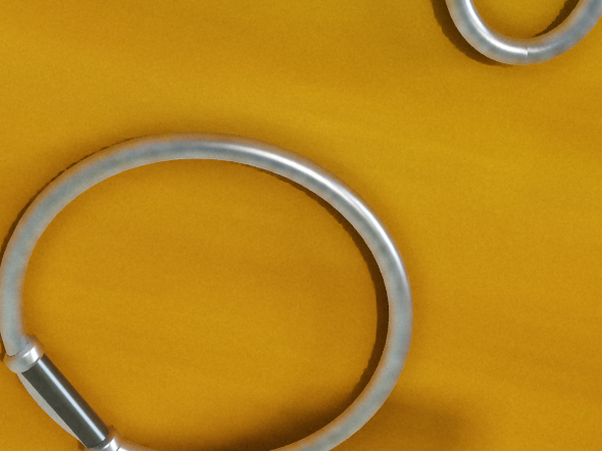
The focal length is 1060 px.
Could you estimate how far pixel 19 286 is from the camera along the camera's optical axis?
12.8 centimetres

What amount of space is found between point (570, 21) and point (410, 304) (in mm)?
38

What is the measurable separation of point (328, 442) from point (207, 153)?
1.72 inches

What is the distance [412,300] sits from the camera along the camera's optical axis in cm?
12.9

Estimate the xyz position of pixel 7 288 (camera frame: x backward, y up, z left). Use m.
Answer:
(-0.127, -0.008, 0.035)

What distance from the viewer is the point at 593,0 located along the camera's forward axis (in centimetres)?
11.1

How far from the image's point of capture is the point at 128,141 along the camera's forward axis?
0.120 meters

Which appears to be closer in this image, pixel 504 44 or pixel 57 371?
pixel 504 44

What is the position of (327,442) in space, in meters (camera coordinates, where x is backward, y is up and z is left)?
(-0.139, -0.028, -0.003)

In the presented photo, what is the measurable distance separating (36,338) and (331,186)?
0.043m

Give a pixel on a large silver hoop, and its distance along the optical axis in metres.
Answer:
(16, 252), 0.125 metres

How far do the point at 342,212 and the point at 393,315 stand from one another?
16 millimetres

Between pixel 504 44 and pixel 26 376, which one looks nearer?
pixel 504 44

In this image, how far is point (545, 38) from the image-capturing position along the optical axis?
0.113 metres

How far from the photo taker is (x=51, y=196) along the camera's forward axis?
0.122 meters

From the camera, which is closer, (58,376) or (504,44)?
(504,44)

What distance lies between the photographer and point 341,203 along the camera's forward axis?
122 mm

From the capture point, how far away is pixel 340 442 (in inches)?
5.46
